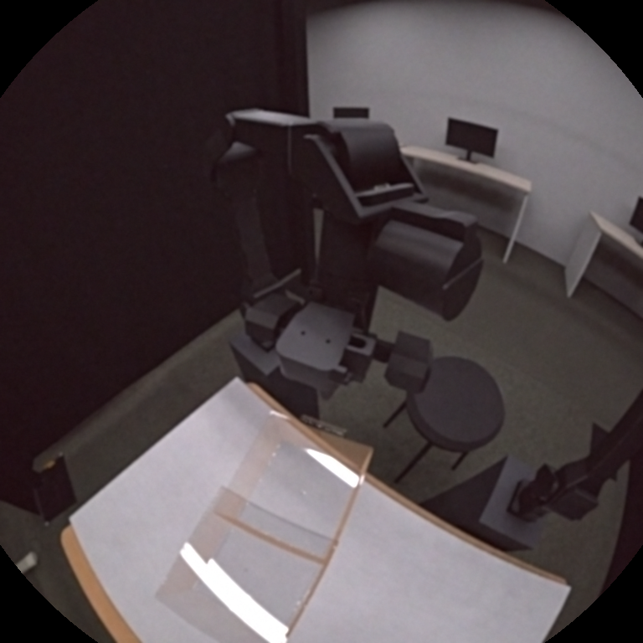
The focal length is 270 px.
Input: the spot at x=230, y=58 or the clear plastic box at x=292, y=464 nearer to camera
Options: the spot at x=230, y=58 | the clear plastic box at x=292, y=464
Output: the clear plastic box at x=292, y=464
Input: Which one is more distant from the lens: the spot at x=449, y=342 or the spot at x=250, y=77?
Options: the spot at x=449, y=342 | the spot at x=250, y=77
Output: the spot at x=449, y=342
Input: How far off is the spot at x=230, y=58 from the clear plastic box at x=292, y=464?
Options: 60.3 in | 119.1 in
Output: 60.3 in
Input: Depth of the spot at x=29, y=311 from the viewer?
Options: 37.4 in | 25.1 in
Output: 25.1 in
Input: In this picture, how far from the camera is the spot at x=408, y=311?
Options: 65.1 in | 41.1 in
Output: 65.1 in
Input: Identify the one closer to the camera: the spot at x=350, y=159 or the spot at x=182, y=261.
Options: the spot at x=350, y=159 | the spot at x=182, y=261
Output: the spot at x=350, y=159
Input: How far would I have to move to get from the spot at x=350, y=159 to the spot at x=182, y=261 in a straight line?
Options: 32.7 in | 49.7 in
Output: 49.7 in
